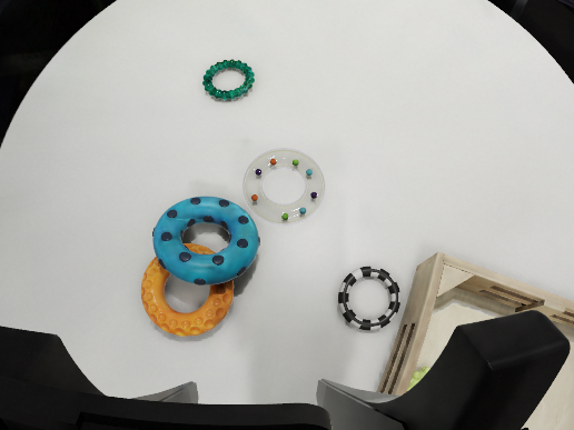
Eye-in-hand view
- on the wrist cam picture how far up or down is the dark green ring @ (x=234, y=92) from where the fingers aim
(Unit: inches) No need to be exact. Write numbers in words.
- Four inches up
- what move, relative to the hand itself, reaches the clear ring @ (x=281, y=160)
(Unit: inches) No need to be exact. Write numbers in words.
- One inch right, two inches up, ten inches forward
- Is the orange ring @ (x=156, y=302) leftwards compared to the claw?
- Yes
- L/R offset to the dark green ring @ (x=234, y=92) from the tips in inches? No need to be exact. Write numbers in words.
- One inch left
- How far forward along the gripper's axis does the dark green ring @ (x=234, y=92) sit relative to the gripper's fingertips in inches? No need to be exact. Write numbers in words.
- Thirteen inches
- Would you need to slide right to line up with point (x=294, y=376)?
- Yes
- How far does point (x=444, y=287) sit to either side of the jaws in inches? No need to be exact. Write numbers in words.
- Six inches right
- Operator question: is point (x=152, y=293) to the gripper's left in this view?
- Yes
